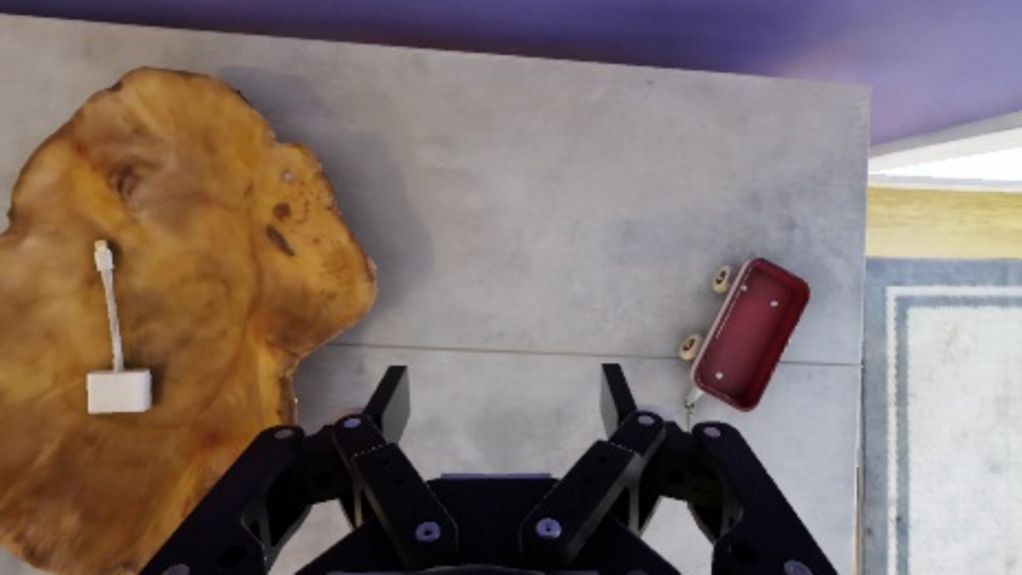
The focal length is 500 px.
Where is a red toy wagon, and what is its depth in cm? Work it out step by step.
Pixel: (719, 360)
Edge pixels: (705, 335), (775, 368)
Size in the image = sqrt((775 - 705)^2 + (368 - 335)^2) = 77 px
Actual size: about 5.1 cm
Depth = focal length * actual size / size in the image = 500 * 5.1 / 77 = 33.1 cm
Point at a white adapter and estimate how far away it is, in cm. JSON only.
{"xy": [106, 391], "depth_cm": 33.4}
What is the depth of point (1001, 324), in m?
1.20
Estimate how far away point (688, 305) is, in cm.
38.5
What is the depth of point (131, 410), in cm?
33.5
